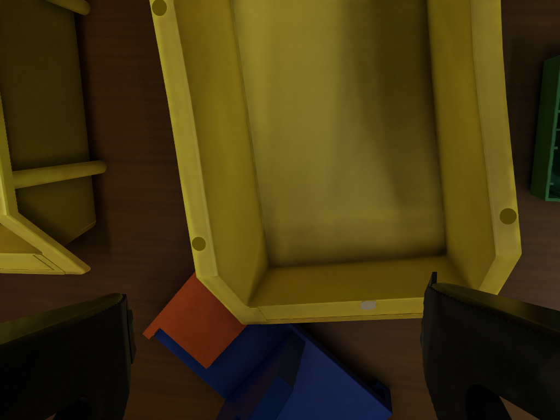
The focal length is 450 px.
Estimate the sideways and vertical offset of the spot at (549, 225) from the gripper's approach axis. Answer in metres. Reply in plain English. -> In the gripper's own frame, pointing the fingers straight at the spot at (549, 225) calls for a shift of 0.134 metres to the right and 0.036 metres down.
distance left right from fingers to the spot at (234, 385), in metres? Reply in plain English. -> With respect to the gripper tips, the lateral displacement of the spot at (234, 385) is 0.025 metres to the left.
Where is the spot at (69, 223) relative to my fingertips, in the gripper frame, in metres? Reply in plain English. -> Using the gripper's own axes, the move from the fingertips to the spot at (69, 223) is 0.112 metres to the left, 0.041 metres down and 0.158 metres forward.
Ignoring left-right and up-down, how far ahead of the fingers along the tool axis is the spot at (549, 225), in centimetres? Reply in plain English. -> In the pointing direction, the distance still to close between the jaws and the spot at (549, 225) is 14.2 centimetres.
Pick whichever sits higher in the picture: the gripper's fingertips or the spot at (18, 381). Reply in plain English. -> The gripper's fingertips are higher in the picture.
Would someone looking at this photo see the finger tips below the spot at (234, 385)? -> No.
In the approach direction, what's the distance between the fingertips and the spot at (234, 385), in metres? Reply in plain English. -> Along where the gripper points, the separation between its tips and the spot at (234, 385) is 0.135 metres.
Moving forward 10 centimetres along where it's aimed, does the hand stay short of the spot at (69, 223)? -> yes
